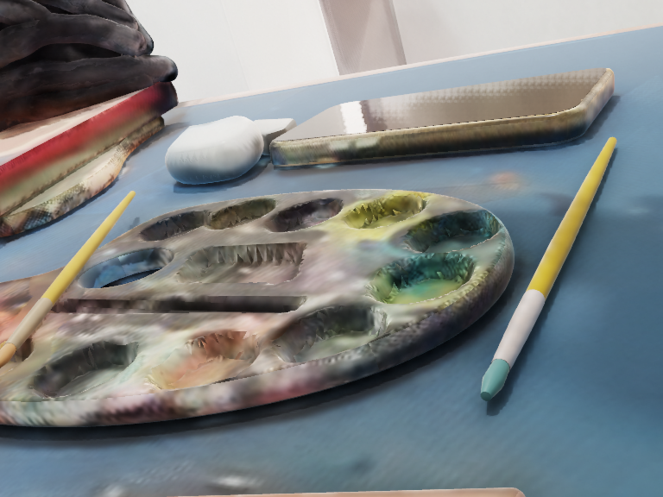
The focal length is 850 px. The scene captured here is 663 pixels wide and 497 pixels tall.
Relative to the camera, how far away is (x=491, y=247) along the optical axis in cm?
23.0

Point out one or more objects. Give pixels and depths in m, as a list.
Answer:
- yellow handled paintbrush [563, 246]: 0.230 m
- red edged board [66, 141]: 0.478 m
- dirty paint palette [188, 353]: 0.222 m
- phone [438, 114]: 0.377 m
- yellow brush [46, 300]: 0.274 m

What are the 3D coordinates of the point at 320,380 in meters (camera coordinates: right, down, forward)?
(-0.003, 0.031, 0.197)

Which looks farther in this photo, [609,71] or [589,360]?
[609,71]

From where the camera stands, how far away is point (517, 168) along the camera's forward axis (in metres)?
0.319

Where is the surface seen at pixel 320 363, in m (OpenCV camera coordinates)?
(-0.002, 0.027, 0.196)

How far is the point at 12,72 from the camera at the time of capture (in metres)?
0.548

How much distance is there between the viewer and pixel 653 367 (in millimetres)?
175

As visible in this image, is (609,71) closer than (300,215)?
No

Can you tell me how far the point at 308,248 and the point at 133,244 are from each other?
0.284ft

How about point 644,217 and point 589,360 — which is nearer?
point 589,360

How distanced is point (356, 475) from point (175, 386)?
6.6 cm

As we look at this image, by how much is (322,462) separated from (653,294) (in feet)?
0.298

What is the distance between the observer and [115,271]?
313mm

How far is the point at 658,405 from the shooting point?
0.535ft

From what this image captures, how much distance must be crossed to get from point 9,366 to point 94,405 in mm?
63

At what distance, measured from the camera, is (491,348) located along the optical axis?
200 millimetres

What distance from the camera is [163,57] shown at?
593mm
